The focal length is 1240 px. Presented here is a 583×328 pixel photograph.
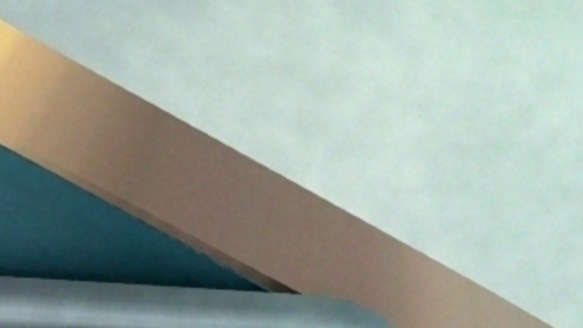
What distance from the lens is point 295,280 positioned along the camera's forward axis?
13.3cm

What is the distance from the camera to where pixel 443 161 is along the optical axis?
0.971 metres

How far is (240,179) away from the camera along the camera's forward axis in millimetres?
145

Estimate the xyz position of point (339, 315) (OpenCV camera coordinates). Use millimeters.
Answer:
(5, 15, 126)

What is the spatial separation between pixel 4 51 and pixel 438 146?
33.02 inches

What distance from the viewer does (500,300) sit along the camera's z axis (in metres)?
0.157

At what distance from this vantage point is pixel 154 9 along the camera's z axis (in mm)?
930

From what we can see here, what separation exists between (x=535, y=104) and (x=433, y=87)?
3.12 inches

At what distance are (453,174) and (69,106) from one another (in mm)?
852

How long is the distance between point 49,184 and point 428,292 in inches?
1.88

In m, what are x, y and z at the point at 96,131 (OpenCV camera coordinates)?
(-0.021, -0.004, 0.136)

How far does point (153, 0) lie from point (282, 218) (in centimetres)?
80.1

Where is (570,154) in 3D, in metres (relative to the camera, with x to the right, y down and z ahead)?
(0.217, -0.007, 0.962)

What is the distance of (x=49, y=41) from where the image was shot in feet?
3.101

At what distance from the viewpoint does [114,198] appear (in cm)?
12.7

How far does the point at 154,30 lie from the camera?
93.7 centimetres

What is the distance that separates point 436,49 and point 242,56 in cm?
14.6

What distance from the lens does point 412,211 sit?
3.252ft
